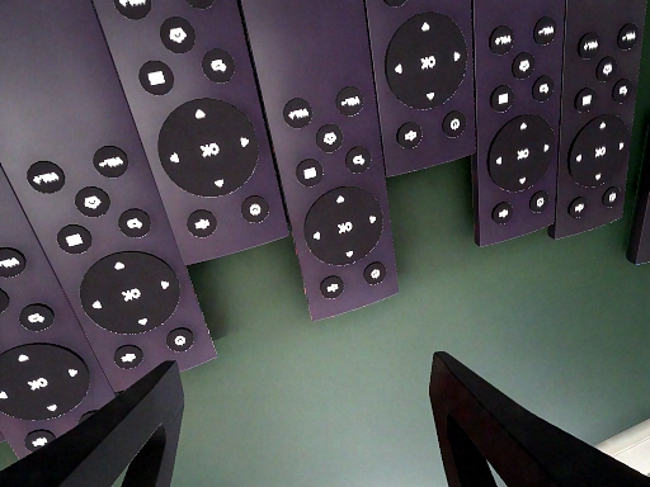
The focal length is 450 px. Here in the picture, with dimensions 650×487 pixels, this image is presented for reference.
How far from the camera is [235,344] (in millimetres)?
210

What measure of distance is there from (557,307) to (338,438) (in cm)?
15.0

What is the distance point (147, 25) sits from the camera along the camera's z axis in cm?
14.1

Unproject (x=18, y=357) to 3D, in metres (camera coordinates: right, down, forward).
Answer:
(-0.111, 0.041, 0.164)

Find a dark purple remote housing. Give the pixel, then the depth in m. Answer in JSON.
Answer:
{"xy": [504, 84], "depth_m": 0.186}

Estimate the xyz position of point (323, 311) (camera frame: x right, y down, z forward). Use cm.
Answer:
(-0.1, 3.0, 20.0)

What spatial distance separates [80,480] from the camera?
0.066 meters

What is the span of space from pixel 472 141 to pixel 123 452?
0.558ft

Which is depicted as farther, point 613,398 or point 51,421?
point 613,398

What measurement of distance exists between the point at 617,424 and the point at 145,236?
1.171 ft

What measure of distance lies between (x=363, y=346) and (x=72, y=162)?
0.512ft

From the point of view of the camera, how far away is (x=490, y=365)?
0.884 feet

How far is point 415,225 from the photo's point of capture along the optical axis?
21.7 cm

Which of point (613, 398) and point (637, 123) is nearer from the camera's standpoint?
point (637, 123)

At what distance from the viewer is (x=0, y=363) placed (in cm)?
16.3

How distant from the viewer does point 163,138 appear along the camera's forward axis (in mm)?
153

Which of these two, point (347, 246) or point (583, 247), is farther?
point (583, 247)

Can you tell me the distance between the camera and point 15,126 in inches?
5.50
